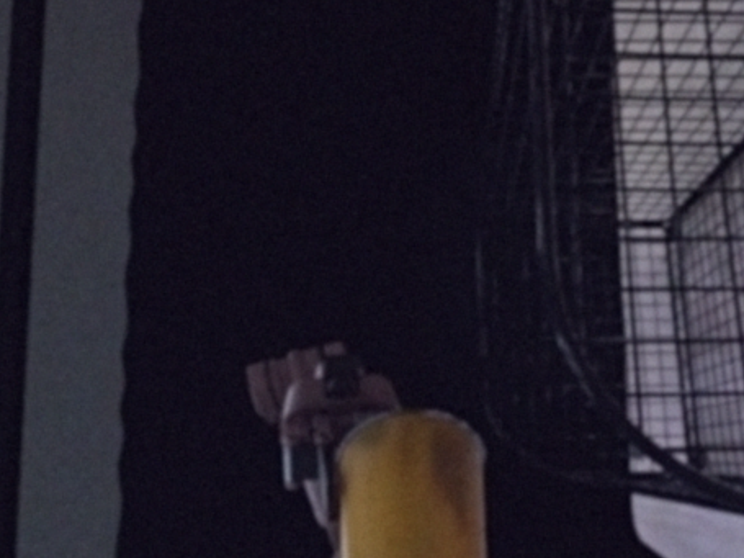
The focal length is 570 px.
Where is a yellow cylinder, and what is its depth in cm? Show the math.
Position in the image: (399, 544)
Edge pixels: (343, 555), (485, 552)
Size in pixels = √((485 - 343)² + (555 - 552)²) = 142 px
Actual size ≈ 6.6 cm
Distance = focal length · actual size / size in pixels = 570 · 6.6 / 142 = 26.5 cm
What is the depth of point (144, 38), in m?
1.509
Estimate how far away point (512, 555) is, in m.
1.393
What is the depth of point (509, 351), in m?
1.432
